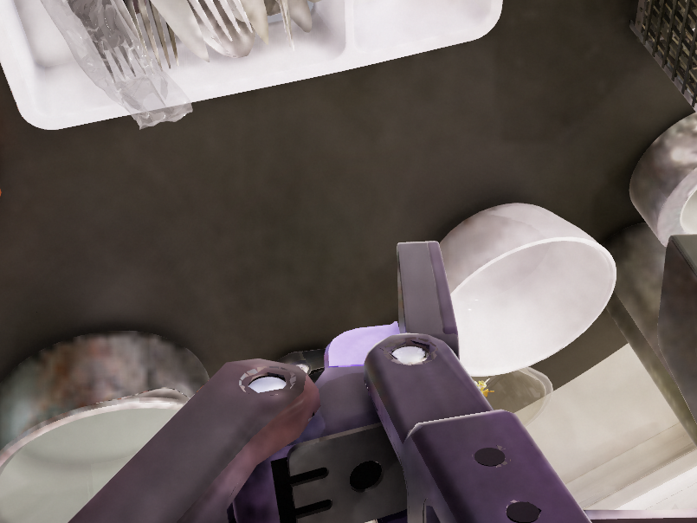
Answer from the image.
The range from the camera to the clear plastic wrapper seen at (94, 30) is 52.2 centimetres.
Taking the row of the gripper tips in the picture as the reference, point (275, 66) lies above it.
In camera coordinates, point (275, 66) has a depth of 57.6 centimetres.
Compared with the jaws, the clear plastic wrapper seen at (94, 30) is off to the left.
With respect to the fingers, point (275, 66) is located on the left.
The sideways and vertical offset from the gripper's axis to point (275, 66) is 8.7 centimetres left and 5.9 centimetres down.
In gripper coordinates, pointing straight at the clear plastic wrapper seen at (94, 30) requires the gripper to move down.
